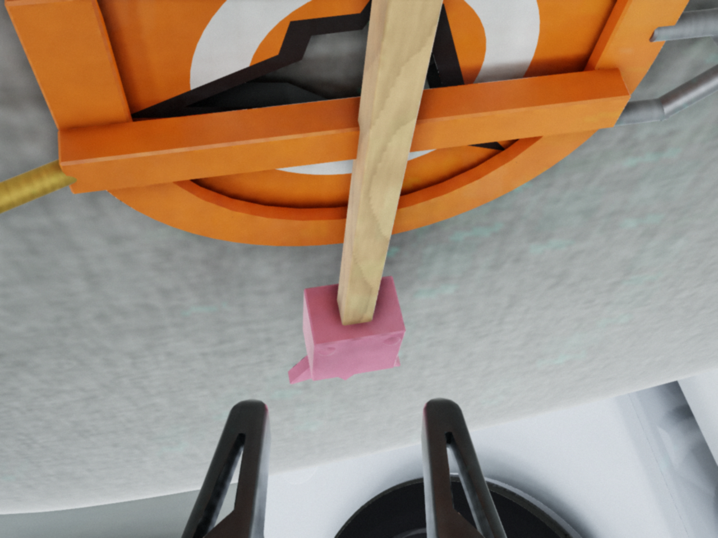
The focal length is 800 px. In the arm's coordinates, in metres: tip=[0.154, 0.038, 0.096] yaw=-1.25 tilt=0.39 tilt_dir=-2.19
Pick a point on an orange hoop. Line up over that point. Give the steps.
Orange hoop: pixel (548, 129)
Spot straight below the gripper: (335, 351)
Offset right in the image: about 0.029 m
Offset up in the image: about 0.045 m
Image right, in the arm's axes = (cos(yaw), sin(yaw)) = (cos(-1.25), sin(-1.25)) = (0.315, -0.949)
Image up, in the arm's axes = (-sin(yaw), cos(yaw)) = (0.949, 0.315)
Move = offset right * image right + offset up * image up = 0.029 * (0.315, -0.949) + 0.045 * (0.949, 0.315) = (0.052, -0.013) m
Target = tip + move = (0.154, 0.038) + (0.052, -0.013) = (0.206, 0.025) m
Length of the move = sqrt(0.052^2 + (-0.013)^2) = 0.054 m
Lined up before the move (within 0.02 m)? 0.054 >= 0.02, so no
